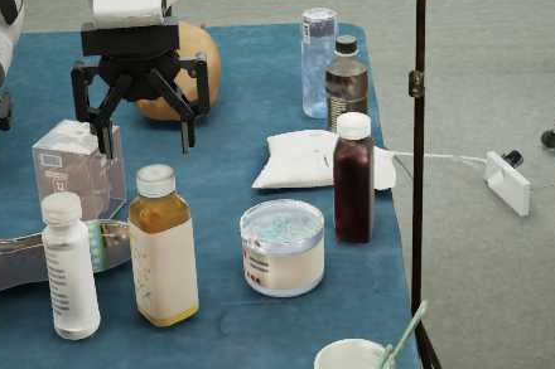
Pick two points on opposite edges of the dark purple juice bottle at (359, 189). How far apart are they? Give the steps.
True size ≈ 5.2 cm
Edge pixels: (333, 189), (374, 189)
Size in pixels = 374 - 333 = 41 px
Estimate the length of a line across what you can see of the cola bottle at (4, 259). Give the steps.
True size ≈ 5.9 cm
Edge pixels: (1, 238), (9, 288)
Size in pixels = √((9 - 1)² + (288 - 238)²) = 51 px
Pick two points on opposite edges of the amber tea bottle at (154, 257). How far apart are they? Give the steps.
True size ≈ 6.9 cm
Edge pixels: (132, 260), (194, 253)
Size in pixels = √((194 - 132)² + (260 - 253)²) = 62 px
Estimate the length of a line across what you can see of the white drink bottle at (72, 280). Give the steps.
True size ≈ 4.7 cm
Edge pixels: (49, 284), (93, 277)
Size in pixels = √((93 - 49)² + (284 - 277)²) = 45 px
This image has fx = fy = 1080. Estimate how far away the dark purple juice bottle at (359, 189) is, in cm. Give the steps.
Distance = focal length · true size / size in pixels = 1080 · 5.2 / 41 = 137.0 cm
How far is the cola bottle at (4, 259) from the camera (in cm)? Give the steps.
Distance = focal length · true size / size in pixels = 1080 · 5.9 / 51 = 124.9 cm
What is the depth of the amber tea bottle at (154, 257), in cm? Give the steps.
Distance = focal length · true size / size in pixels = 1080 · 6.9 / 62 = 120.2 cm
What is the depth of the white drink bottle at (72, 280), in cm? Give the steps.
Distance = focal length · true size / size in pixels = 1080 · 4.7 / 45 = 112.8 cm
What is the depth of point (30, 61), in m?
1.911
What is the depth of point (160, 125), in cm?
166.2
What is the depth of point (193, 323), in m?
1.208
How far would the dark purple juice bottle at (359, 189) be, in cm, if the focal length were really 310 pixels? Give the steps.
Distance = focal length · true size / size in pixels = 310 · 5.2 / 41 = 39.3 cm
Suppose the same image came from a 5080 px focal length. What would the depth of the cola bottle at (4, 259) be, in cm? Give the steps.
Distance = focal length · true size / size in pixels = 5080 · 5.9 / 51 = 587.7 cm
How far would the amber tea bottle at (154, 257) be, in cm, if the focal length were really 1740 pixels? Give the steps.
Distance = focal length · true size / size in pixels = 1740 · 6.9 / 62 = 193.6 cm
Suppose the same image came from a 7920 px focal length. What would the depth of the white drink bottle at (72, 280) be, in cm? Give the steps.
Distance = focal length · true size / size in pixels = 7920 · 4.7 / 45 = 827.2 cm
